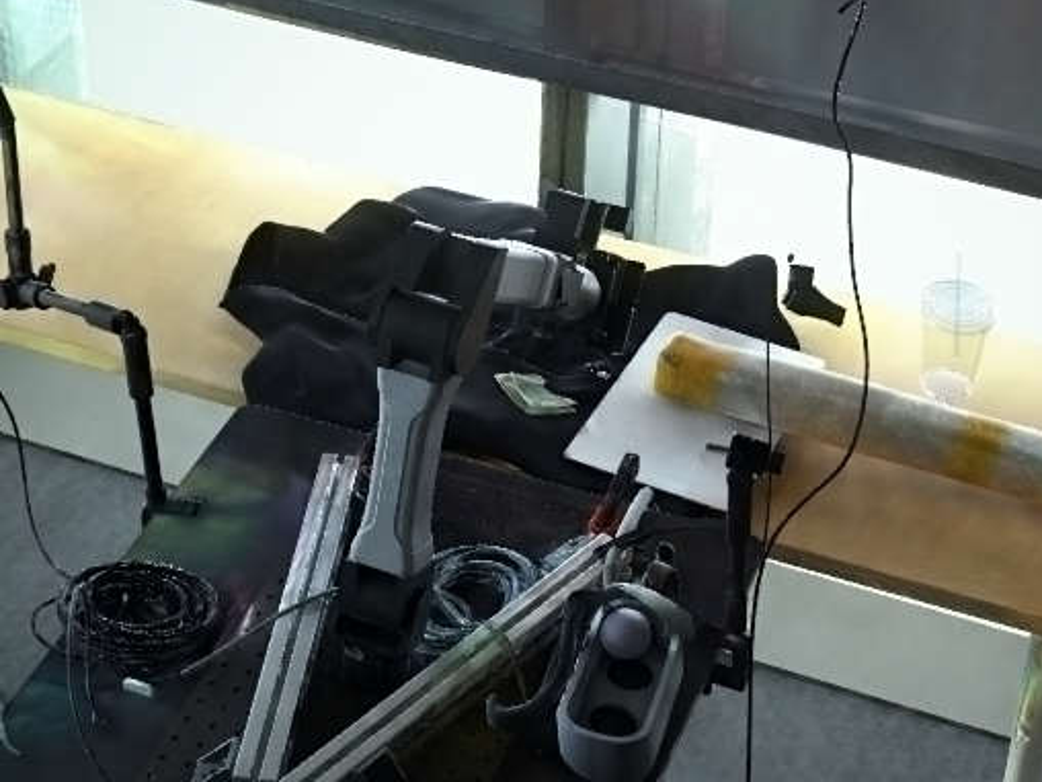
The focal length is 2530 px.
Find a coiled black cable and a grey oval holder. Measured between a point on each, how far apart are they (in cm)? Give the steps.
Coiled black cable: pixel (204, 639), depth ~ 241.9 cm
Grey oval holder: pixel (599, 733), depth ~ 226.3 cm
Difference in the image plane ~ 38.7 cm
Depth difference = 241.9 - 226.3 = 15.6 cm
Total distance = sqrt(difference in the image plane**2 + depth difference**2) = sqrt(38.7**2 + 15.6**2) = 41.7 cm
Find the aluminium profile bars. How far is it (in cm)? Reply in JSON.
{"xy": [419, 707], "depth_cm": 231.5}
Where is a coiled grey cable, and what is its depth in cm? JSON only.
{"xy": [530, 571], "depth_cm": 250.8}
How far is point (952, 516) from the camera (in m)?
2.708
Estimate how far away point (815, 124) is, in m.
2.958
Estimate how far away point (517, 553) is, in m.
2.552
